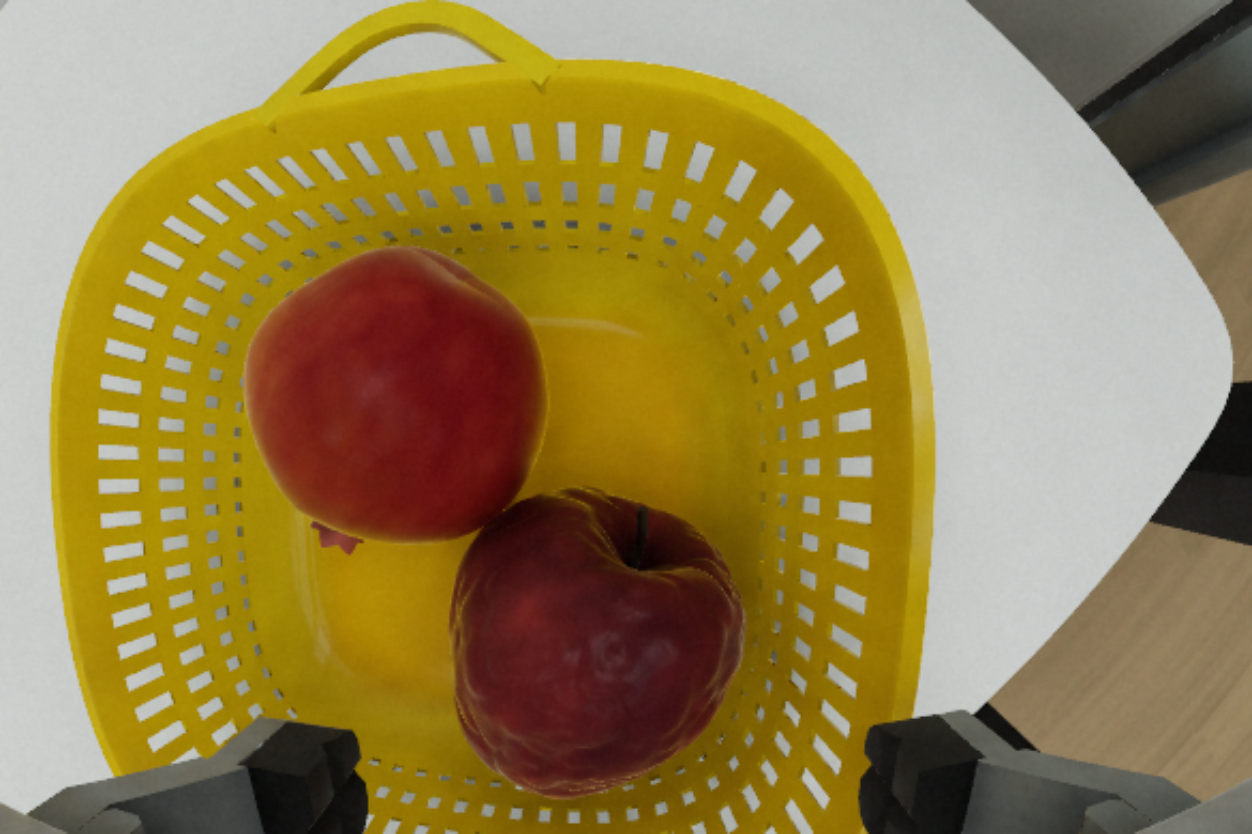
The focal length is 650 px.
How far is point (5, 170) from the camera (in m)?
0.208
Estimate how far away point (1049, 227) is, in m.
0.173
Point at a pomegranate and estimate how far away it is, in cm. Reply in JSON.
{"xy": [349, 390], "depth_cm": 11.4}
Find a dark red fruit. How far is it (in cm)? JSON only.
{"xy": [638, 646], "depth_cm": 11.7}
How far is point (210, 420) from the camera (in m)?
0.165
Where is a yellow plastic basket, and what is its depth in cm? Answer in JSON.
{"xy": [679, 433], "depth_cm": 18.3}
